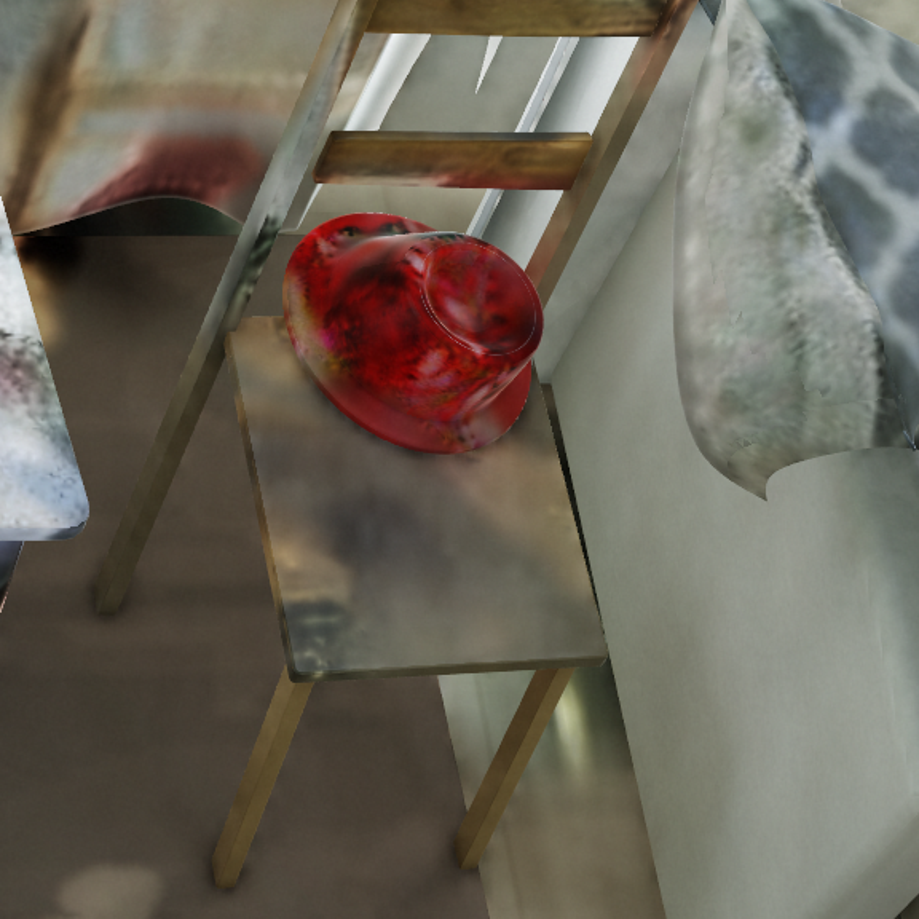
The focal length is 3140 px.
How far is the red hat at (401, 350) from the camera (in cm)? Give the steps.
Physical size ≈ 17.6 cm
Endpoints: (378, 436), (435, 228)
Apparent size = √((435 - 378)² + (436 - 228)²) = 216 px
Distance from the camera = focal length × physical size / apparent size = 3140 × 17.6 / 216 = 255.9 cm
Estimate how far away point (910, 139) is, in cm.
238.2
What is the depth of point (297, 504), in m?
2.50
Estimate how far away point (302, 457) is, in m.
2.52
